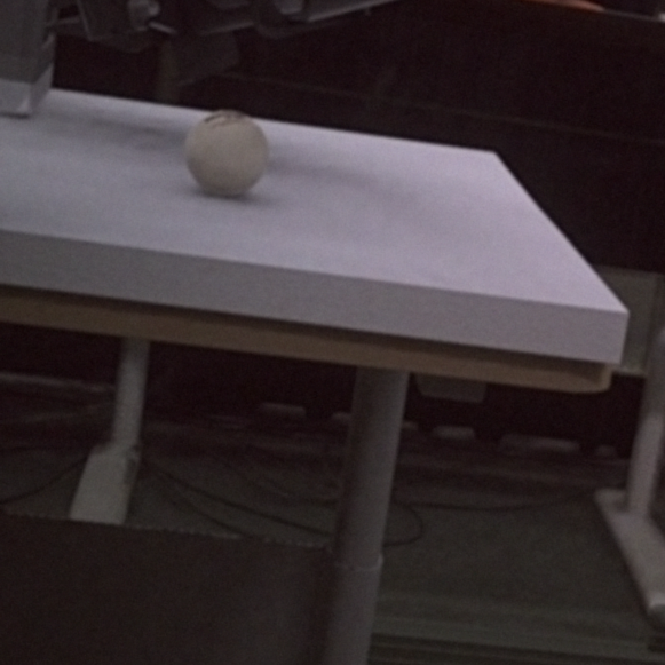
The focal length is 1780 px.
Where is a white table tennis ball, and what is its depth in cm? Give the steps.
Position in the image: (243, 157)
Edge pixels: (184, 152), (268, 152)
Apparent size = 268 - 184 = 84 px
True size ≈ 3.9 cm
Distance from the camera = focal length · true size / apparent size = 1780 · 3.9 / 84 = 82.6 cm
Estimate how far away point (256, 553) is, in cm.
122.0
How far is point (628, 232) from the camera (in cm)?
296.5
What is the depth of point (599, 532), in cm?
261.2
